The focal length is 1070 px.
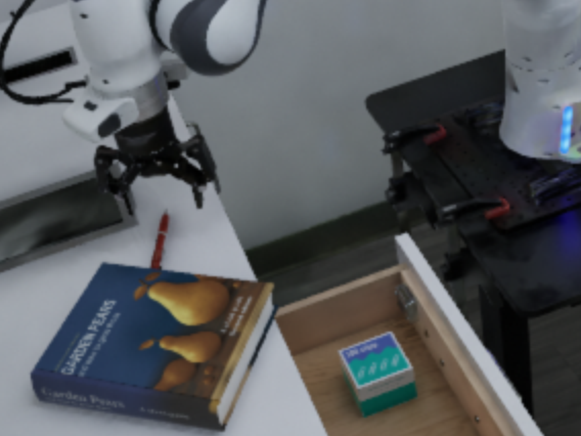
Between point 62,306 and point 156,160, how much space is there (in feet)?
0.762

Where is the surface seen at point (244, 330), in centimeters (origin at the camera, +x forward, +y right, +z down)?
(124.5, -5.3, 13.0)

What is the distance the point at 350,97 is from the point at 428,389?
115.6cm

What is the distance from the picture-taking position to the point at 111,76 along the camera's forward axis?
1.236m

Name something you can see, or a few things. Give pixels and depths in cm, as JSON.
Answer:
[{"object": "book", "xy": [187, 334], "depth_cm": 125.4}]

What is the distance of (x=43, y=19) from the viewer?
6.629ft

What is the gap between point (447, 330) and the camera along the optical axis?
52.98 inches

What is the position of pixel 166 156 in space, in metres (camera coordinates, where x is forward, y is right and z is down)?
(1.347, -0.156, -0.077)

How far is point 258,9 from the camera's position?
120.1cm

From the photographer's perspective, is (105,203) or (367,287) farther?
(105,203)

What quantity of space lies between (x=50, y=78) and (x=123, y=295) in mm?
658

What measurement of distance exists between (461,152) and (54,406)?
74.9cm

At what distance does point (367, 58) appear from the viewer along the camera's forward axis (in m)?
2.382

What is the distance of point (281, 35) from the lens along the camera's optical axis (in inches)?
89.81

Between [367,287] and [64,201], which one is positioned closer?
[367,287]

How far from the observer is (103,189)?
1.381 metres

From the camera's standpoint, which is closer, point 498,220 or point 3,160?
point 498,220

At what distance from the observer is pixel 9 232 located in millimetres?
1611
